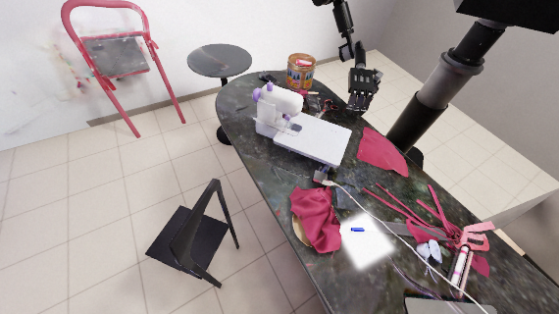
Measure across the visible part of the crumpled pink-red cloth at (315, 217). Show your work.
True span ≈ 21.3 cm
Edge pixels: (308, 189), (325, 253)
Apparent span = √((325 - 308)² + (253 - 189)²) = 66 px
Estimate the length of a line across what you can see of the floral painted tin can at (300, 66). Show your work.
True span ≈ 20.3 cm
Edge pixels: (299, 91), (302, 53)
Apparent span = √((302 - 299)² + (91 - 53)²) = 38 px
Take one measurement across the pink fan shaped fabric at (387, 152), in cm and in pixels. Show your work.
True span ≈ 20.1 cm
Edge pixels: (360, 141), (405, 160)
Apparent span = √((405 - 360)² + (160 - 141)²) = 49 px
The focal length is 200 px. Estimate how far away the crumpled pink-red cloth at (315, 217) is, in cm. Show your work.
Distance = focal length × true span / apparent span = 200 × 21.3 / 66 = 64.5 cm
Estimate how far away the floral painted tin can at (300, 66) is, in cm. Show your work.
Distance = focal length × true span / apparent span = 200 × 20.3 / 38 = 106.8 cm
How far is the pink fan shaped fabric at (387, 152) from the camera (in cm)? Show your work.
Distance = focal length × true span / apparent span = 200 × 20.1 / 49 = 82.0 cm
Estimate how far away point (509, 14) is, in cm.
63.4
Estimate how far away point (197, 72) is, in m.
1.278
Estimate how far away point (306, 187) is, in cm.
73.9
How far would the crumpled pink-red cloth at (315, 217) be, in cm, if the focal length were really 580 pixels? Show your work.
Distance = focal length × true span / apparent span = 580 × 21.3 / 66 = 187.2 cm
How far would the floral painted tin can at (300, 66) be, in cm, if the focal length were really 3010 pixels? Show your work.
Distance = focal length × true span / apparent span = 3010 × 20.3 / 38 = 1608.0 cm
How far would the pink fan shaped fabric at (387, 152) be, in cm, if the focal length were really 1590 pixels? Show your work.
Distance = focal length × true span / apparent span = 1590 × 20.1 / 49 = 652.2 cm
